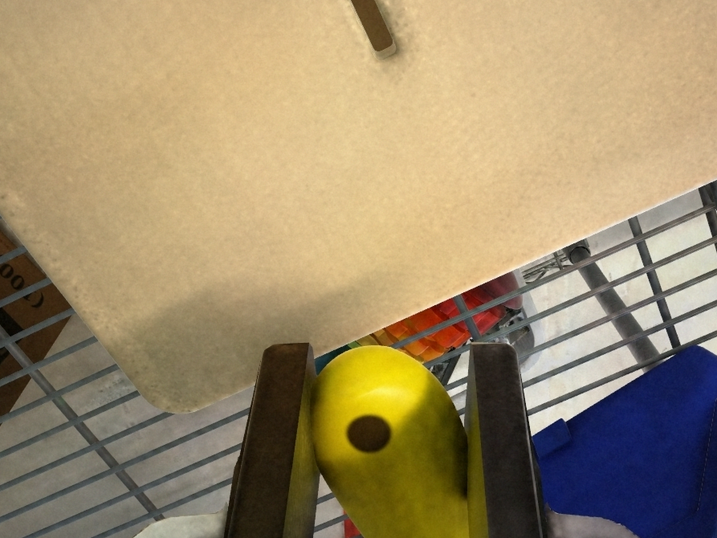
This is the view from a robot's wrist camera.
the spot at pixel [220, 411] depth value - 130.2 cm
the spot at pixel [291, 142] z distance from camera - 12.8 cm
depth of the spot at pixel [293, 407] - 9.5 cm
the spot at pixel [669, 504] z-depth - 32.8 cm
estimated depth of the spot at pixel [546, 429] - 42.7 cm
